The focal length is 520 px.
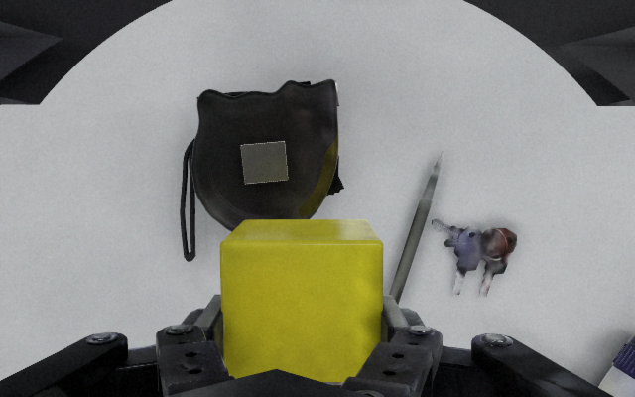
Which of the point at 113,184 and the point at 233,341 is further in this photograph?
the point at 113,184

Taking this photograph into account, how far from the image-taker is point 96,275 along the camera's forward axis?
0.295 metres

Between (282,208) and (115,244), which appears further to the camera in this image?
(115,244)

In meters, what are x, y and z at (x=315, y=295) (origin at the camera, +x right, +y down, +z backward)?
(-0.001, 0.029, -0.159)

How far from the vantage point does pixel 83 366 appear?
0.116 meters

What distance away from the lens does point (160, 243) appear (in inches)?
11.59

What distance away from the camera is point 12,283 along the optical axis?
0.293m

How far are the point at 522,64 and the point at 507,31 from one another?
20 mm

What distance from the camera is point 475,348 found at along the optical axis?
0.129 metres

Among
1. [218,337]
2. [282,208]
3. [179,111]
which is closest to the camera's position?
[218,337]

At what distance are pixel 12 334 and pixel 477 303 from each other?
0.874ft

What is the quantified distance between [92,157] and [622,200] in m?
0.302

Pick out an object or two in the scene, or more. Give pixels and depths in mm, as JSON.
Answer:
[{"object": "tape measure", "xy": [298, 139], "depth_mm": 240}]

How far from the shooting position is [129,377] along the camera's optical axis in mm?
128

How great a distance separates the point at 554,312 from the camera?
12.05 inches

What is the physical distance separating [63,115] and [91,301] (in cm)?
10.5

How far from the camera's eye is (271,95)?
240mm

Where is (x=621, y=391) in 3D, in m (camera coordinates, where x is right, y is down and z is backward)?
(0.162, 0.103, -0.279)
